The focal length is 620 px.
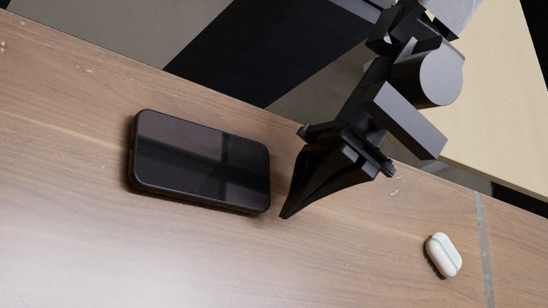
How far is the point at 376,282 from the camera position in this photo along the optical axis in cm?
79.0

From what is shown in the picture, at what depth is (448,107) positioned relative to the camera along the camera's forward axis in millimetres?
1496

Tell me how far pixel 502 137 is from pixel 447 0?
40.10 inches

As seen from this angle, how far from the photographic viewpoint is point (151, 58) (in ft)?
5.89

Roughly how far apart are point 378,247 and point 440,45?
0.30 meters

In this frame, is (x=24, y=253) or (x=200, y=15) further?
(x=200, y=15)

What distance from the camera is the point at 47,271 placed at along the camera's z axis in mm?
551

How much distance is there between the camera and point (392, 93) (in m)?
0.59

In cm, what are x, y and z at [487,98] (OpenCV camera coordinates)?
(55.6, -14.4, 162.2)

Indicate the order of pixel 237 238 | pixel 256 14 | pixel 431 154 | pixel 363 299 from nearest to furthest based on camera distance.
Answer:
pixel 431 154, pixel 237 238, pixel 363 299, pixel 256 14

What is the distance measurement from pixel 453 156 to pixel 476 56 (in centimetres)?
37.6

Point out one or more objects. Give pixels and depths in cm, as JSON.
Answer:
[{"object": "white earbud case", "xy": [449, 255], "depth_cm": 86.2}, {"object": "black phone", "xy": [236, 163], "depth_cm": 69.8}]

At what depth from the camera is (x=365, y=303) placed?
76.6 cm

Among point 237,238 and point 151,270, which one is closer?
point 151,270

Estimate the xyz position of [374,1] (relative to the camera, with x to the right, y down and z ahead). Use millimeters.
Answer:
(162, -246, 1002)

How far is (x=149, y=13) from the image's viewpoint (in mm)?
1849

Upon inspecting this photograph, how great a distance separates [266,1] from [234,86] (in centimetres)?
18.7

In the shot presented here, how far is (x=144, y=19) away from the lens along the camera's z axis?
182.9 cm
